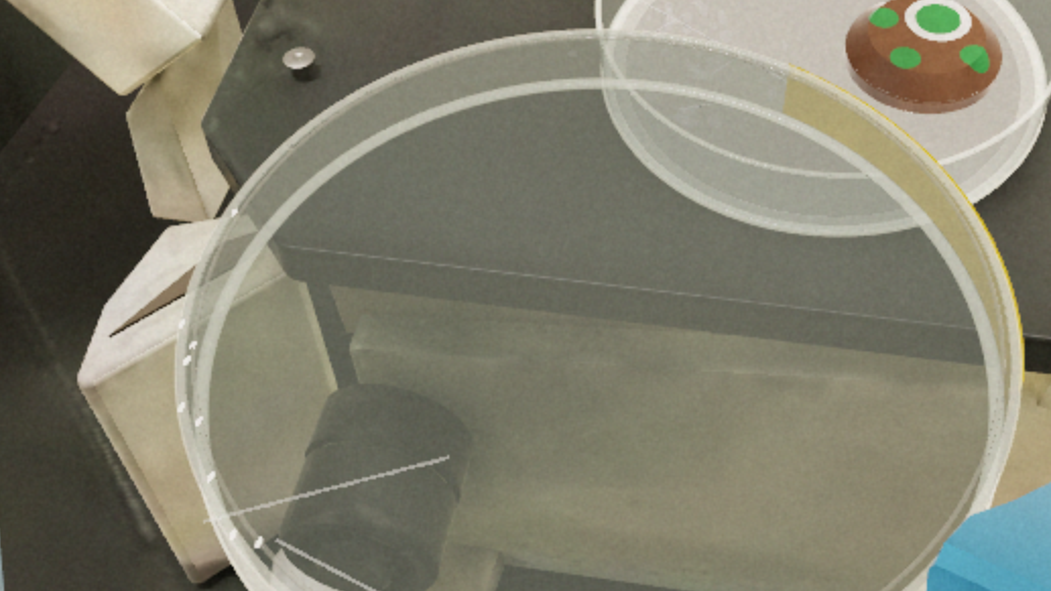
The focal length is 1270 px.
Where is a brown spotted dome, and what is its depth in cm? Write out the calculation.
Position in the image: (901, 72)
Opposite edges: (844, 53), (1002, 53)
Size in pixels = 1002 - 844 = 158 px
Actual size ≈ 3.1 cm
Depth = focal length × actual size / size in pixels = 1270 × 3.1 / 158 = 24.9 cm
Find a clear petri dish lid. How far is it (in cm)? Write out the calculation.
Position in the image: (533, 504)
Opposite edges: (174, 378), (1024, 378)
Size in pixels = 1024 - 174 = 850 px
Actual size ≈ 9.3 cm
Depth = focal length × actual size / size in pixels = 1270 × 9.3 / 850 = 13.9 cm
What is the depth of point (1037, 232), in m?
0.237
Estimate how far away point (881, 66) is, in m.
0.248
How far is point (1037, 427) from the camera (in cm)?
28.9
